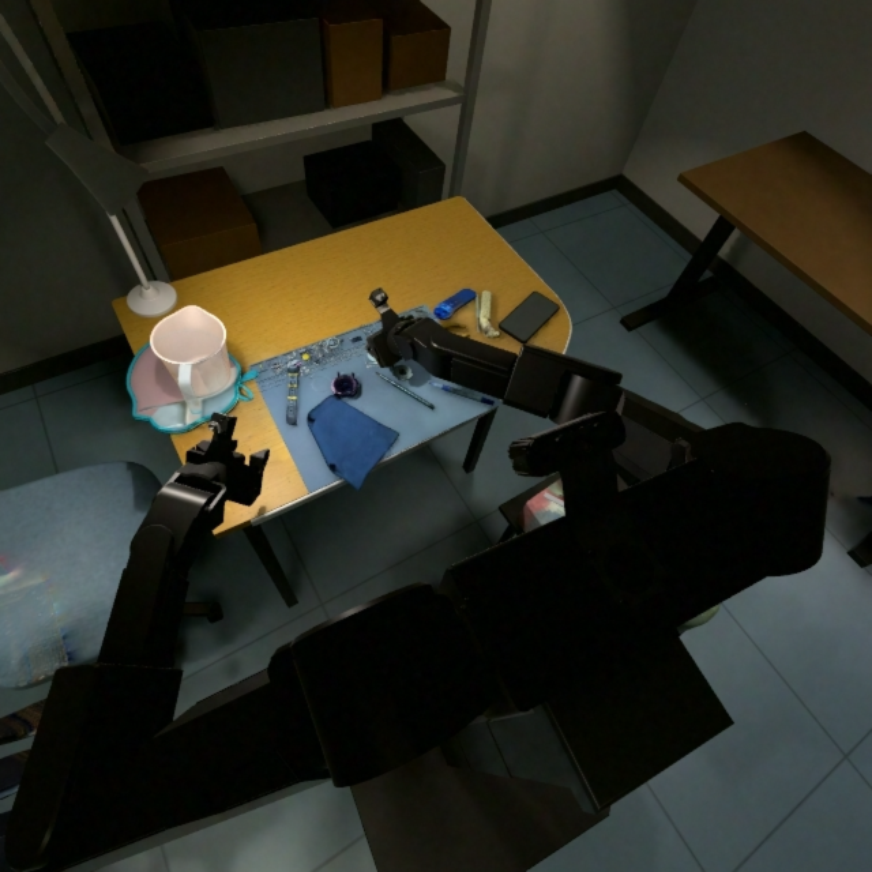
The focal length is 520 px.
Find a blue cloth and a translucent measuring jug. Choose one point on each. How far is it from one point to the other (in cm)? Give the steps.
Blue cloth: pixel (356, 442), depth ≈ 100.0 cm
Translucent measuring jug: pixel (183, 333), depth ≈ 99.2 cm
Offset across the image ≈ 38.9 cm
Depth offset = 100.0 - 99.2 = 0.8 cm
Distance = sqrt(offset across the image^2 + depth offset^2) = sqrt(38.9^2 + 0.8^2) = 38.9 cm
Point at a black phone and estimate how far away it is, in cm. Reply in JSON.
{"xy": [526, 322], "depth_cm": 120.6}
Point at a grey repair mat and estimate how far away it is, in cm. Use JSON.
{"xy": [417, 428], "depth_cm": 103.6}
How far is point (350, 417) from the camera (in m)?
1.027
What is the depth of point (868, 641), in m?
1.807
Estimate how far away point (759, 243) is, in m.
1.726
